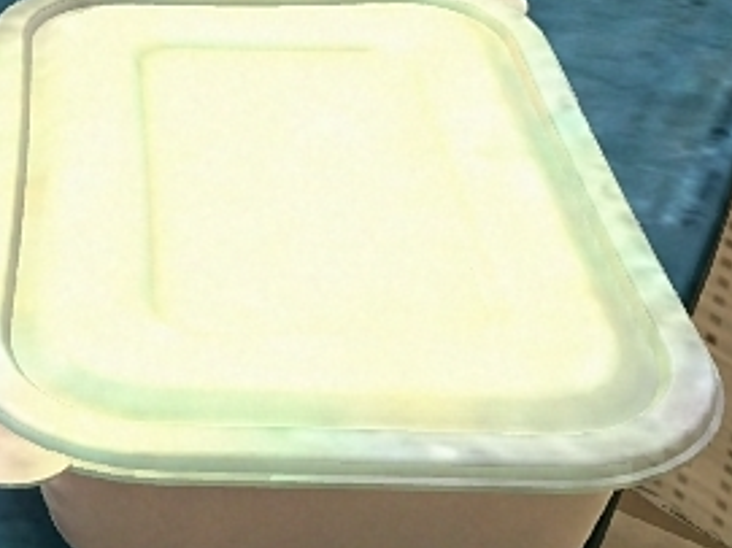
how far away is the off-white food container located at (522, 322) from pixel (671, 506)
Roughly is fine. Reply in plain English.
Straight-line distance, pixel (671, 506) to the off-white food container located at (522, 322): 113 cm.
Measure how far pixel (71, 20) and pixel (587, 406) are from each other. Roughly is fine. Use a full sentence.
The real-world distance between pixel (71, 20) and pixel (587, 406) is approximately 18 cm.
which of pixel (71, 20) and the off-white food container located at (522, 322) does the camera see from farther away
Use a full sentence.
For pixel (71, 20) versus the off-white food container located at (522, 322), the deeper object is pixel (71, 20).
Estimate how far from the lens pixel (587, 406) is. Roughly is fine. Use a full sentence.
The z-distance from the camera to pixel (587, 406) is 31 cm.
